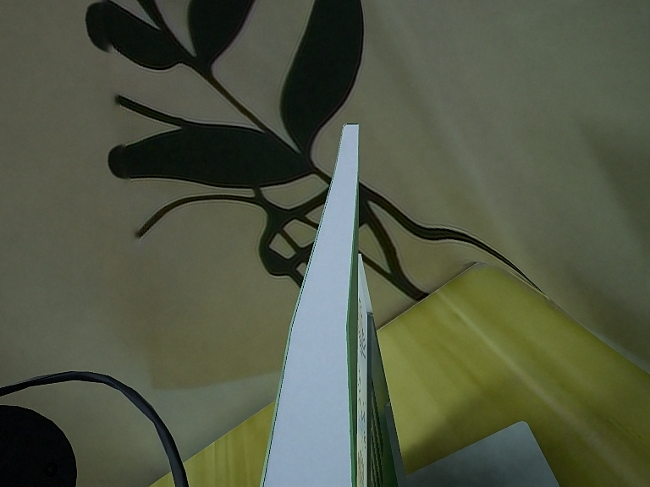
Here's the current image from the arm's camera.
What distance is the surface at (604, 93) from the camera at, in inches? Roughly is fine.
Approximately 7 inches.
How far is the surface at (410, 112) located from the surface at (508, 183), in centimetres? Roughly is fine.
Approximately 15 centimetres.
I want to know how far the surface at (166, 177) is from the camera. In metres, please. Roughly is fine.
About 0.48 metres.
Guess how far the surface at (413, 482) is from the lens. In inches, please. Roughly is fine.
15 inches from the camera.
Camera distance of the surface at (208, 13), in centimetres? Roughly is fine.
44 centimetres from the camera.
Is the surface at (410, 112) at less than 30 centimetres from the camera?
nope
